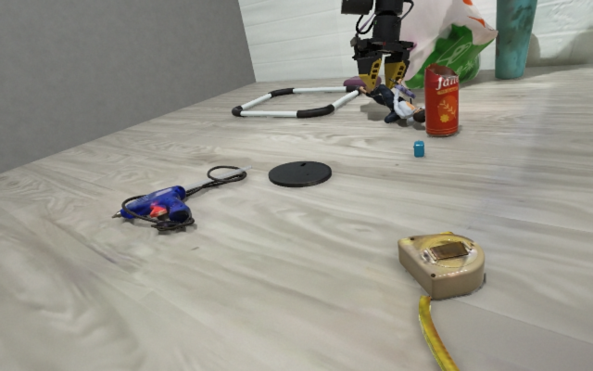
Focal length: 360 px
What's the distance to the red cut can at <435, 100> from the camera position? The red cut can at <435, 100> sits about 24.8in away.
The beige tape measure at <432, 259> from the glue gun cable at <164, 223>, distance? ~14.6in
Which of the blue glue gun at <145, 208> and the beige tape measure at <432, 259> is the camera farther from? the blue glue gun
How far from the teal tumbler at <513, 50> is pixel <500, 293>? My estimate is 32.7in.
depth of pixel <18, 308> Depth: 16.5in.
